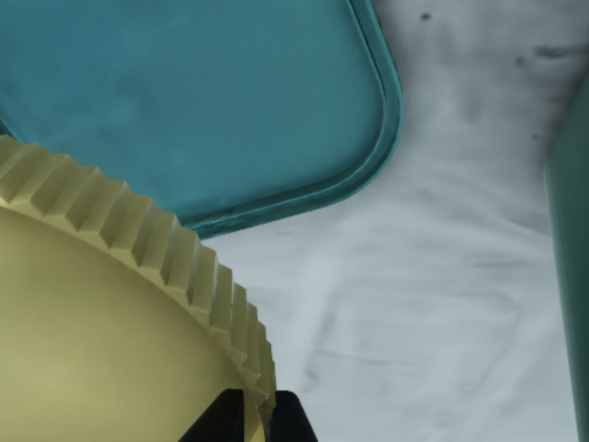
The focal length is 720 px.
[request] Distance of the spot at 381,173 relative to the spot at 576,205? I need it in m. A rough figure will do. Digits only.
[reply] 0.09
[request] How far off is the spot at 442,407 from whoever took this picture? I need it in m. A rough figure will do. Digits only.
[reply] 0.41
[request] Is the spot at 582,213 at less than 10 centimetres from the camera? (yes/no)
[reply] No
